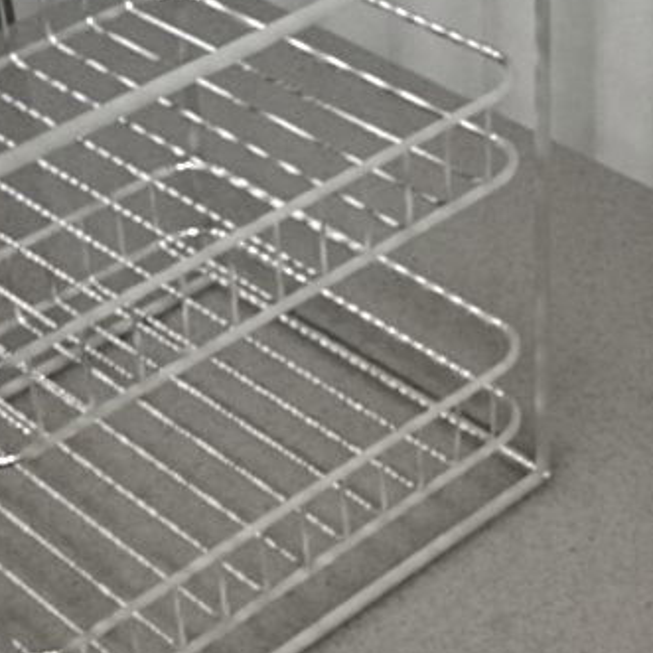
1. the spot at [330, 62] further than 2 m from cam
Format: JSON
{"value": false}
2. What's the distance from my viewpoint to the wire rack at [273, 32]? I need it in meters. Format: JSON
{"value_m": 0.879}
3. In this picture, how far from the camera is the spot at [618, 48]? I need it in meters. Format: JSON
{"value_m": 1.407}
4. How much greater is the camera distance to the spot at [241, 565] than to the spot at [296, 18]? I need it in meters. Format: JSON
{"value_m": 0.255}
5. If I'm looking through this camera, how far away is the spot at [523, 310]? I need it in meters. Format: JSON
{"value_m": 1.320}
